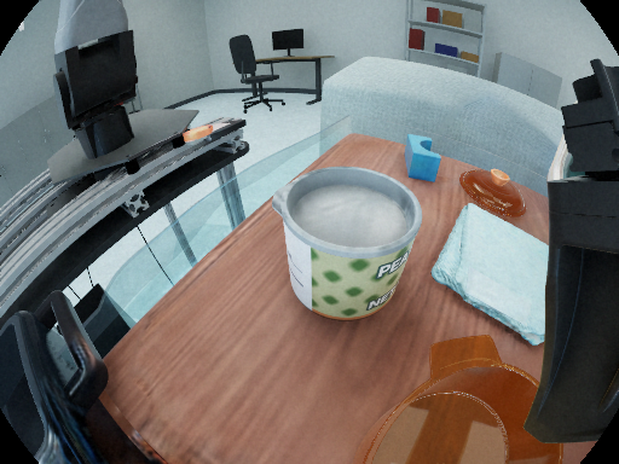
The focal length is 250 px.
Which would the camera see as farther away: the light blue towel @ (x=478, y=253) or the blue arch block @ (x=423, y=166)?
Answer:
The blue arch block.
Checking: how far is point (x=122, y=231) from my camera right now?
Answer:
7.2 inches.
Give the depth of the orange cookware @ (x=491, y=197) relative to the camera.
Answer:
7.6 inches.
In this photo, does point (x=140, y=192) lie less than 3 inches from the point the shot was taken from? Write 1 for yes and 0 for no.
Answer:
0
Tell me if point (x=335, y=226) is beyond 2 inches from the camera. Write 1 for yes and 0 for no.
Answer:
1
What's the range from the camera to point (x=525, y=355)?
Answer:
3.7 inches.
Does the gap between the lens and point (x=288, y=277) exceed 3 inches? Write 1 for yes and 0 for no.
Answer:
1
